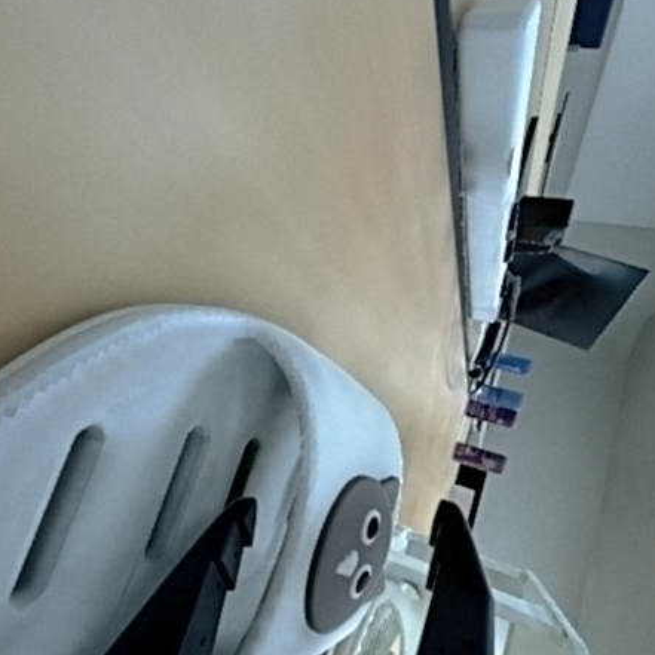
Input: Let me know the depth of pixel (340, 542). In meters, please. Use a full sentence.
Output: The estimated depth of pixel (340, 542) from the camera is 0.096 m.
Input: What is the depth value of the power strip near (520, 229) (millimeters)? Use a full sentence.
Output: Looking through the camera, the power strip near (520, 229) is about 394 mm away.
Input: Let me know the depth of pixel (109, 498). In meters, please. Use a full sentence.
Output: The z-distance from the camera to pixel (109, 498) is 0.086 m.
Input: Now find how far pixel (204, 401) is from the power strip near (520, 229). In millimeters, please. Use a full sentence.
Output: Measured point to point, the power strip near (520, 229) and pixel (204, 401) are 384 mm apart.
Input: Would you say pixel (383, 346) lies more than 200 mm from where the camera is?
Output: yes
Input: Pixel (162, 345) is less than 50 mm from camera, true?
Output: no
